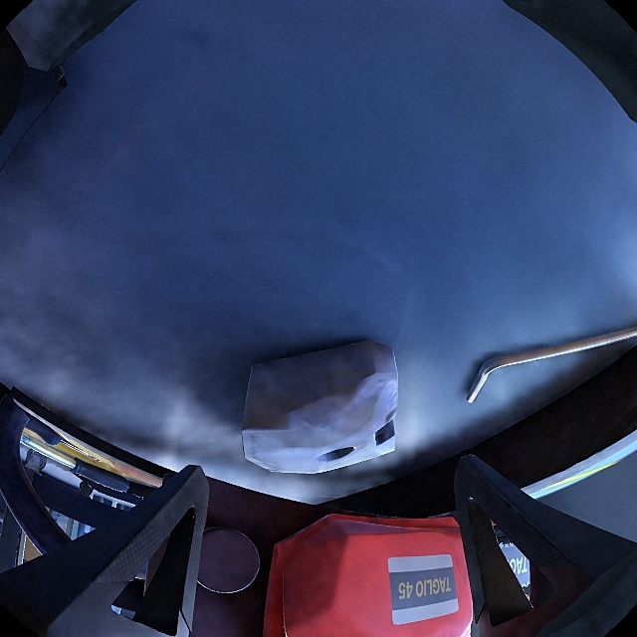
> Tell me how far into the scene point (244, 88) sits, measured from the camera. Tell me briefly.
Depth: 1.5 inches.
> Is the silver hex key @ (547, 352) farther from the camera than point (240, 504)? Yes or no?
no
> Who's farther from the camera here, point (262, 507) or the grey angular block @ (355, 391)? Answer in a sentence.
Point (262, 507) is the farther one.
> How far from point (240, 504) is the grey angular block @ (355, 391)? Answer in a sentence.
I get 4.8 inches.
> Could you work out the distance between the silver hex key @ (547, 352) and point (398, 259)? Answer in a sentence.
It's about 3.1 inches.
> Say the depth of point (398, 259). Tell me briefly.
Looks like 2.6 inches.
